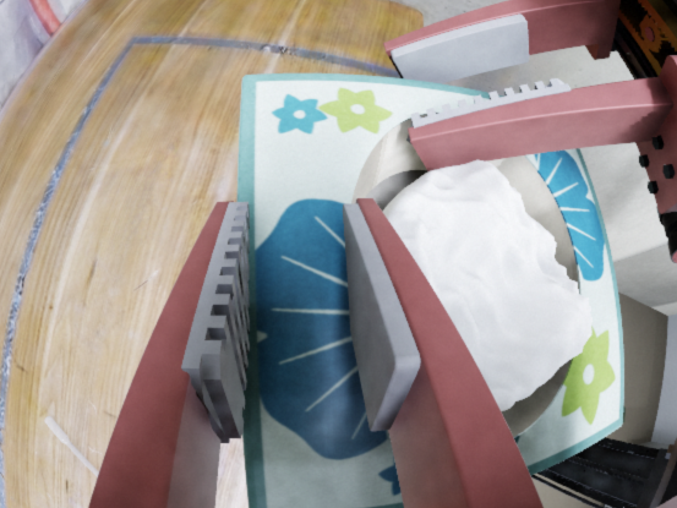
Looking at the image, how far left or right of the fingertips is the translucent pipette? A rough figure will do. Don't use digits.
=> Left twenty-eight centimetres.
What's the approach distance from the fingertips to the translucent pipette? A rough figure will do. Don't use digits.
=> Six centimetres.
